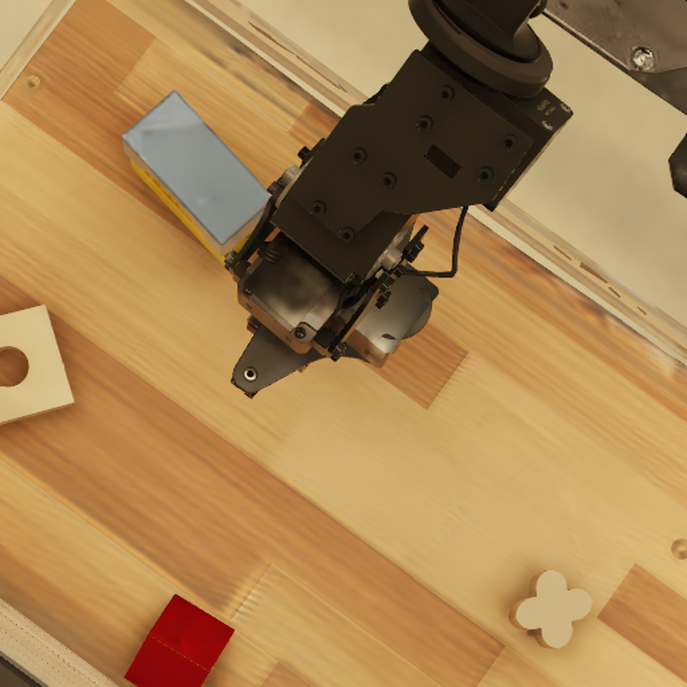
Give the depth of the arch block located at (226, 199) relative to the camera. Use millimetres. Tell me briefly.
Answer:
Maybe 986 mm.
Give the depth of the red block located at (200, 635) relative to the camera. Use millimetres. Tell me briefly.
Answer:
Maybe 1014 mm.
Give the depth of point (22, 604) relative to the camera. Use millimetres. Tell me briefly.
Answer:
Maybe 1022 mm.
Give the depth of the natural wood block located at (35, 345) relative to the camera. Use millimetres. Tell me briefly.
Answer:
Maybe 1026 mm.
Give the depth of the wooden clover-shaped block located at (552, 631) relative to the camera. Use millimetres. Tell me briefly.
Answer:
Maybe 1004 mm.
Give the depth of point (2, 181) relative to the camera. Use millimetres. Tell me briefly.
Answer:
Maybe 1044 mm.
Report the depth value at point (260, 442). Use millimetres. Answer in a sentence.
Answer:
The camera is 1035 mm from point (260, 442).
